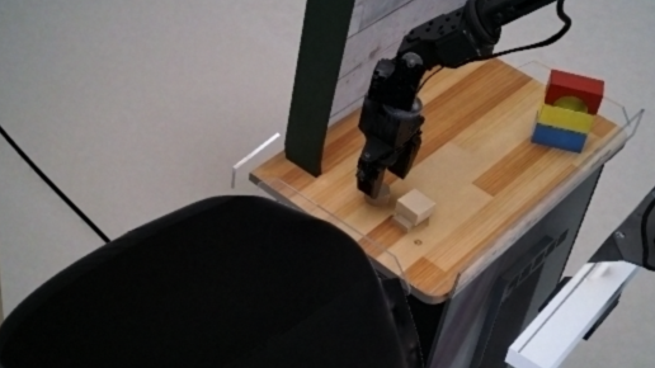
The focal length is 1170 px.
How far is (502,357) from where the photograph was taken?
1502 mm

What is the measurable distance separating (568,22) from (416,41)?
139mm

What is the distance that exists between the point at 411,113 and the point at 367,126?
57mm

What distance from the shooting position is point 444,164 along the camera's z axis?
1.313 m

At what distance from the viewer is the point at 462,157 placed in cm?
132.6

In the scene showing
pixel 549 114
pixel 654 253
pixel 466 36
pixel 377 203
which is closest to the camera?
pixel 466 36

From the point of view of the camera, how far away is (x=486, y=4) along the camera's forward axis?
42.00 inches

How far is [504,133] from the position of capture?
1.368m

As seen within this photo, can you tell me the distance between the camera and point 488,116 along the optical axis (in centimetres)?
138.9

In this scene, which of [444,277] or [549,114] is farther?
[549,114]

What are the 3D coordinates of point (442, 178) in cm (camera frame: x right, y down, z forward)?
(12.7, -0.6, 129.5)

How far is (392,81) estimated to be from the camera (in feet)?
3.660

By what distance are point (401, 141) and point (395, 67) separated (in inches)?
3.97

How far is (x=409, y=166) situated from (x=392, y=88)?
135 mm

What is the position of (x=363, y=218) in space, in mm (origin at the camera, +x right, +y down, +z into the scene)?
(38, 37, 1230)

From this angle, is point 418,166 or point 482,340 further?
point 482,340

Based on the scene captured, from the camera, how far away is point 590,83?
1.313m
